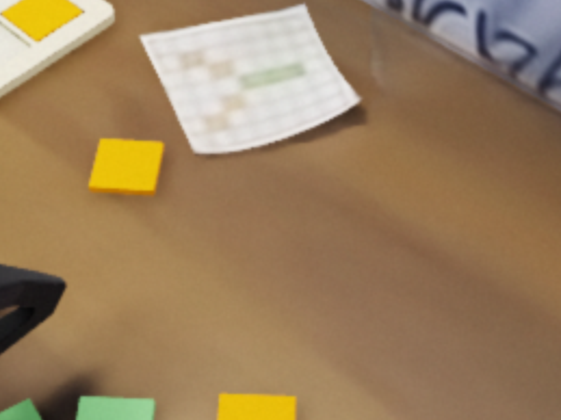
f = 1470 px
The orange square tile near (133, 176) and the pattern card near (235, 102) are 6 centimetres apart.
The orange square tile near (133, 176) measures 3 centimetres across.
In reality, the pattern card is 7 centimetres wide.
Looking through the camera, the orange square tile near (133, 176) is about 58 centimetres away.
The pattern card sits 60 centimetres from the camera.
